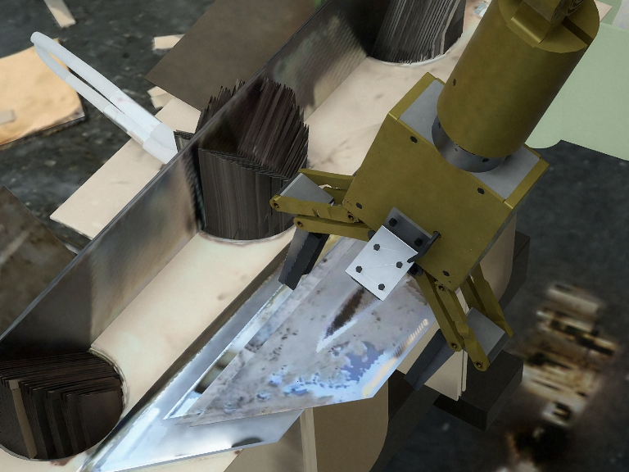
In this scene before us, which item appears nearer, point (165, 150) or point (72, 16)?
point (165, 150)

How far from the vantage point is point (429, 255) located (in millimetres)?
853

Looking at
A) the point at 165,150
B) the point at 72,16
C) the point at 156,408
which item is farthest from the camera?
the point at 72,16

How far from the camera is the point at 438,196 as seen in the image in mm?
814

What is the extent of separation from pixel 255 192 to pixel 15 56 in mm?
797

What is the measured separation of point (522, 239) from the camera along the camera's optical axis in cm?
142.8

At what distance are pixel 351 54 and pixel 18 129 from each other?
628 mm

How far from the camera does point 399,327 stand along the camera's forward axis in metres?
1.00

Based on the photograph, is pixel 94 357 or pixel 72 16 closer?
pixel 94 357

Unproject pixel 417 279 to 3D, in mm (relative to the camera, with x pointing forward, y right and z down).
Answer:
(883, 59, 25)

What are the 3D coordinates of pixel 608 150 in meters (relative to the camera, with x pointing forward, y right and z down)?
(1.625, 0.313, -0.091)

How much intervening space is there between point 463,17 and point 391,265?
390mm

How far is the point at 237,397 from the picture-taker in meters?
0.96

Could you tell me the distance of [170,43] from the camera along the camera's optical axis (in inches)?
69.82

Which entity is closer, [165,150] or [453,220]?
[453,220]

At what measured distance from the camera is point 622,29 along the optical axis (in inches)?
59.25

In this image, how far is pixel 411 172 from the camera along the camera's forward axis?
0.81 m

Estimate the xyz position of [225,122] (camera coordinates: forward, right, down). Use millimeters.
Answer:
(1039, -60, -77)

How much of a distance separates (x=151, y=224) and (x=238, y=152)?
0.311 ft

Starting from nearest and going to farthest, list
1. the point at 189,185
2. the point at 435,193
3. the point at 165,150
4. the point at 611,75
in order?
the point at 435,193 < the point at 189,185 < the point at 165,150 < the point at 611,75

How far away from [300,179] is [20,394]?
21.1 centimetres

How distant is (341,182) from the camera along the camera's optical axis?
914mm

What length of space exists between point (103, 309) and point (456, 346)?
0.801 feet
